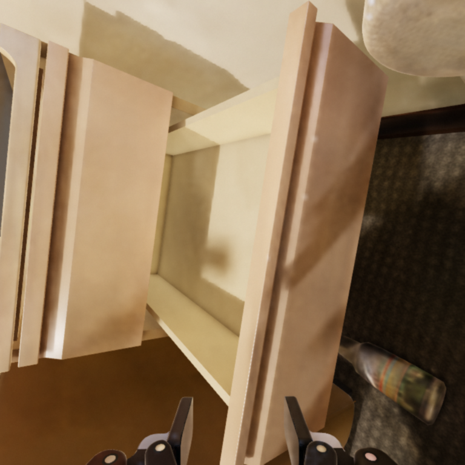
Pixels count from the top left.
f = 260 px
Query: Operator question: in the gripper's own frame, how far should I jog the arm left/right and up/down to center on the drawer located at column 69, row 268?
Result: Left 213 millimetres, up 71 millimetres
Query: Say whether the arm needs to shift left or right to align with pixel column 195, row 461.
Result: Left
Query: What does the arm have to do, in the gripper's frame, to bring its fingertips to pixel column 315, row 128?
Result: Right 65 millimetres, up 195 millimetres, forward 48 millimetres
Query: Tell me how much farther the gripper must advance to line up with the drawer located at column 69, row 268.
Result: 177 millimetres
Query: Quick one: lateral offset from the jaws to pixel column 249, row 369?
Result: Right 10 millimetres
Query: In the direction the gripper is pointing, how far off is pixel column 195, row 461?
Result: 207 millimetres
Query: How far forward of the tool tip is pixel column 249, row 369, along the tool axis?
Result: 57 millimetres
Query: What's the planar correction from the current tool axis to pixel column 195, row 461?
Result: Left 53 millimetres, down 187 millimetres
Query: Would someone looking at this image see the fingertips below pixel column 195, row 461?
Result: No
